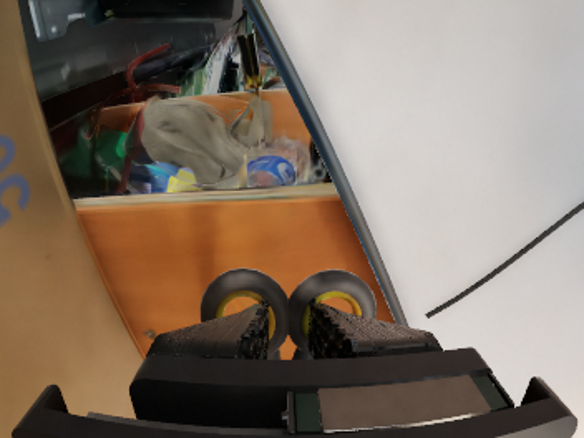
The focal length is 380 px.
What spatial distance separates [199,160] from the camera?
574mm

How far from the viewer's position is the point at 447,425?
5.2 cm

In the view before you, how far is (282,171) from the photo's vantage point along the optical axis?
0.656 m

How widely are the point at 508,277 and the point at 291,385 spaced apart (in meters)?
0.205

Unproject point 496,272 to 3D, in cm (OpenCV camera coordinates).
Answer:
(12.6, 3.4, 20.8)

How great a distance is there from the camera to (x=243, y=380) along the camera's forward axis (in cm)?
6.3

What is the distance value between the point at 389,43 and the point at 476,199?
9.4cm

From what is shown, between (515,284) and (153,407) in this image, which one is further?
(515,284)

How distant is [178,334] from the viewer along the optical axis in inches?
3.08

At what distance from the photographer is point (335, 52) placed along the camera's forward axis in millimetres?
153

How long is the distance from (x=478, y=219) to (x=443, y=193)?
0.096 feet

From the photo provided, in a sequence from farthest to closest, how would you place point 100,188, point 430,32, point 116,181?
point 100,188 → point 116,181 → point 430,32

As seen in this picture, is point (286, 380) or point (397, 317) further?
point (397, 317)

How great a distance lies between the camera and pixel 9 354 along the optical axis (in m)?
0.156

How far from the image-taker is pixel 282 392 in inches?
2.45

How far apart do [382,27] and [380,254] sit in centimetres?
11.8

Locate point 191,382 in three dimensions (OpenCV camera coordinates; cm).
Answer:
(-1.8, 2.9, 6.2)

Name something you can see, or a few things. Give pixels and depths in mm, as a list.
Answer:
- screwdriver (244,40): 584 mm
- grey cloth rag (183,130): 553 mm
